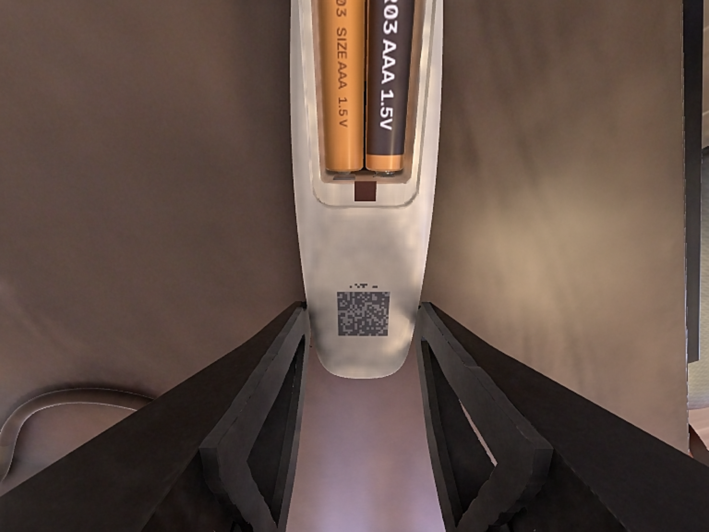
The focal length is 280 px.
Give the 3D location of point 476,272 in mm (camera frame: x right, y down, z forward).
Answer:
(53, 3, 120)

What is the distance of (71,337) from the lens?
140 mm

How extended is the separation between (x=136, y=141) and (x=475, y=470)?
153 millimetres

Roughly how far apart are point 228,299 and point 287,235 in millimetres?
44

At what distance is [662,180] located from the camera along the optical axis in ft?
0.336

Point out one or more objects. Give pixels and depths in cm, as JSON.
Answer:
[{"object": "dark brown cord", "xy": [17, 420], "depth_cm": 15.5}, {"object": "orange black battery", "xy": [387, 90], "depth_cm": 6.3}]

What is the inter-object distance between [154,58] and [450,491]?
0.156m

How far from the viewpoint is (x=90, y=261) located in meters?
0.122

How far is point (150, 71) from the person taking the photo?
92 mm

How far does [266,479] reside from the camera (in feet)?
0.242

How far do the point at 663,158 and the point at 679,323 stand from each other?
0.268 ft

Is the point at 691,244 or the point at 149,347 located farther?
the point at 691,244

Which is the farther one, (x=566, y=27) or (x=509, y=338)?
(x=509, y=338)

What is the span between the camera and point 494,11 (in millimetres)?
84

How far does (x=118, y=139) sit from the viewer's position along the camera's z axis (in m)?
0.101

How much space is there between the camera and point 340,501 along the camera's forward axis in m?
0.196

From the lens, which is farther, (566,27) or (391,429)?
(391,429)

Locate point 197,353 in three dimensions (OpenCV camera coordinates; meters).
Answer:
(-0.081, 0.045, 0.142)
